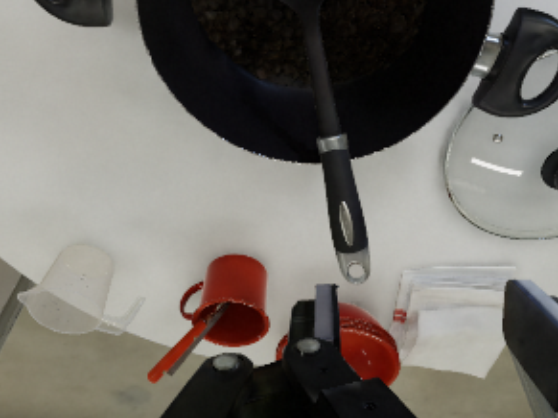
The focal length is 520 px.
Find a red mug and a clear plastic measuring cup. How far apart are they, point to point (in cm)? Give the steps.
Red mug: at (252, 317), depth ≈ 65.2 cm
Clear plastic measuring cup: at (54, 301), depth ≈ 62.7 cm
Offset in the image plane ≈ 23.9 cm
Depth offset = 65.2 - 62.7 = 2.5 cm
Distance = sqrt(offset in the image plane^2 + depth offset^2) = sqrt(23.9^2 + 2.5^2) = 24.0 cm
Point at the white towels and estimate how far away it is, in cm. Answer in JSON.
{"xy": [480, 326], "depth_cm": 68.6}
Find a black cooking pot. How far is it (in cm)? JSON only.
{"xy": [399, 96], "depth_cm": 45.5}
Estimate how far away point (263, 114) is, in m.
0.470
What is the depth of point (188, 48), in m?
0.441
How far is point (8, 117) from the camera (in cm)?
52.1
